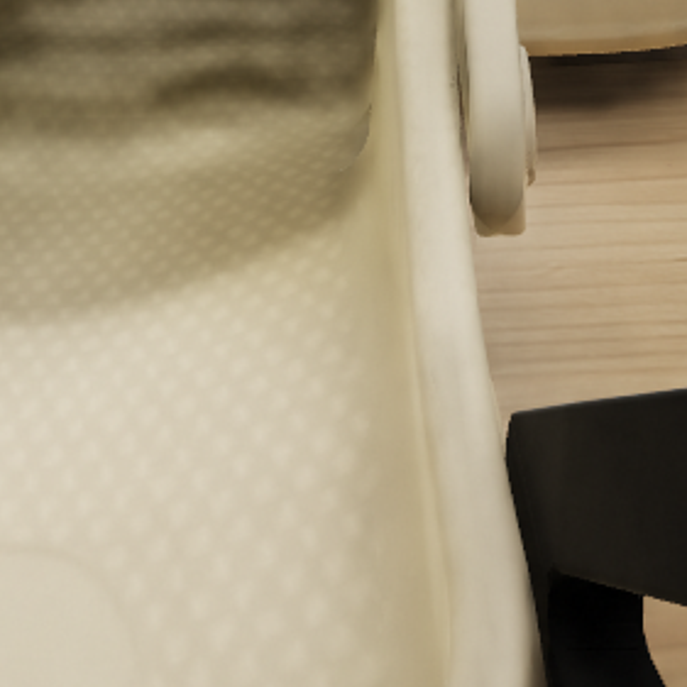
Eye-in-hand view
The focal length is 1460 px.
Compare the depth of the spot at pixel column 556, row 546 and the spot at pixel column 365, row 463. Which is farther? Use a full sentence.
Given the spot at pixel column 556, row 546 and the spot at pixel column 365, row 463, the farther one from the lens is the spot at pixel column 365, row 463.

I need to know if the spot at pixel column 40, row 143 is closer than 15 cm to the camera. Reply YES or NO.
NO

From the camera's point of view, which is nearer: the spot at pixel column 108, row 619 or the spot at pixel column 583, row 218? Use a full sentence.
Between the spot at pixel column 108, row 619 and the spot at pixel column 583, row 218, the one more in the foreground is the spot at pixel column 108, row 619.

depth from camera for the spot at pixel column 433, row 360
[centimetres] Use a full sentence.
From the viewpoint of this photo, the spot at pixel column 433, row 360 is 10.5 cm away.

camera to the spot at pixel column 125, row 206 distance pls
[centimetres] Use a full sentence.
Seen from the camera, the spot at pixel column 125, row 206 lies at a depth of 18.9 cm.

Estimate, in the real 3D scene, the distance from the spot at pixel column 365, row 463 to the spot at pixel column 108, row 619. [centimetres] Use a full sentence.
The vector from the spot at pixel column 365, row 463 to the spot at pixel column 108, row 619 has a length of 2.5 cm.

How far from the spot at pixel column 125, row 206 is the spot at pixel column 583, row 218 (centimetres)? Use a full sentence.
The 3D distance between the spot at pixel column 583, row 218 and the spot at pixel column 125, row 206 comes to 11.4 cm.

